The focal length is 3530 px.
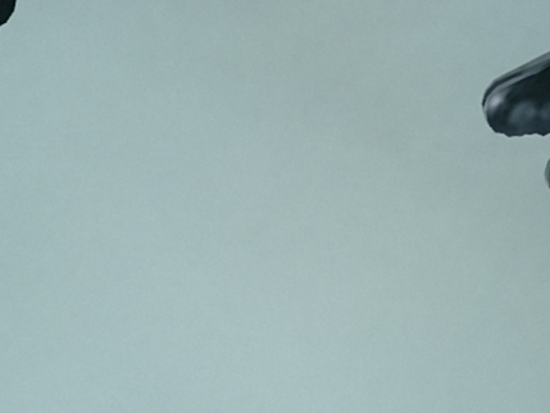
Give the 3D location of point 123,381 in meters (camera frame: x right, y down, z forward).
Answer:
(-0.029, 0.034, 0.676)

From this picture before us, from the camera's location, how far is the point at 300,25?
71.5 cm

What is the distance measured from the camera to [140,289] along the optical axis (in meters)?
0.69

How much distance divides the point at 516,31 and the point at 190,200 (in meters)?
0.07

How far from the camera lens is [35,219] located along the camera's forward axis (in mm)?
697

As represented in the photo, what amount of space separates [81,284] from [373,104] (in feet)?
0.23

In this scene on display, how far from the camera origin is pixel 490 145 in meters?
0.69

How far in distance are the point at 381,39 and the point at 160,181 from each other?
54 mm

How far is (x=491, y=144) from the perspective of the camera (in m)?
0.69

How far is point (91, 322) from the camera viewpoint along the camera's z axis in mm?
684

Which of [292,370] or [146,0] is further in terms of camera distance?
[146,0]

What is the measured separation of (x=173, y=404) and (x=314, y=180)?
56 millimetres

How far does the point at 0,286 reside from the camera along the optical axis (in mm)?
690

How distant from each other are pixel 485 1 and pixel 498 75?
18 millimetres

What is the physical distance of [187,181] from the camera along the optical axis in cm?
69.8

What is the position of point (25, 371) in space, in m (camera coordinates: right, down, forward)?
(-0.048, 0.032, 0.680)

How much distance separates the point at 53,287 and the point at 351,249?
59 millimetres

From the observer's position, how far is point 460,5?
0.71 m

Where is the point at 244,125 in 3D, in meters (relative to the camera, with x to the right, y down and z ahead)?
(-0.006, -0.016, 0.704)
